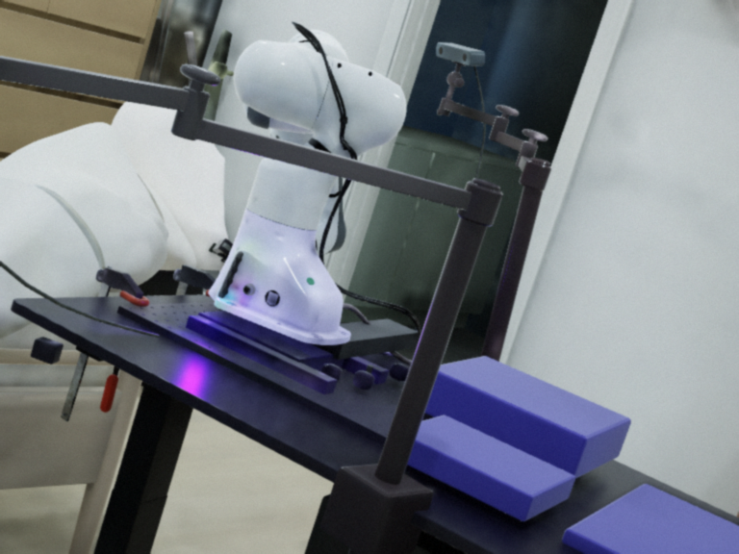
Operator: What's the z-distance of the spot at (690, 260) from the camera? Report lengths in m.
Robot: 3.51 metres
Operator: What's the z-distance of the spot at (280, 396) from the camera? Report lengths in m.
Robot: 1.69 metres
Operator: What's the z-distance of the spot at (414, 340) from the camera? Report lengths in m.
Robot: 2.07 metres
